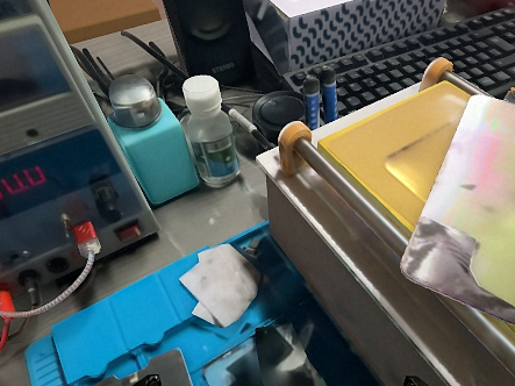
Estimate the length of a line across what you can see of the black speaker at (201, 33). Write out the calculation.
Physical size ≈ 9.1 cm
Edges: (173, 40), (247, 23)
Apparent size = √((247 − 173)² + (40 − 23)²) = 76 px
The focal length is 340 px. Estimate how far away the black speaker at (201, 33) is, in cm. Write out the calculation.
Distance from the camera = focal length × physical size ÷ apparent size = 340 × 9.1 ÷ 76 = 40.7 cm
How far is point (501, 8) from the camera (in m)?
0.49
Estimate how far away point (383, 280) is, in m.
0.18
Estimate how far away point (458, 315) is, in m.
0.15
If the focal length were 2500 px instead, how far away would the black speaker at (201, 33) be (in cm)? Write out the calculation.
Distance from the camera = focal length × physical size ÷ apparent size = 2500 × 9.1 ÷ 76 = 299.3 cm
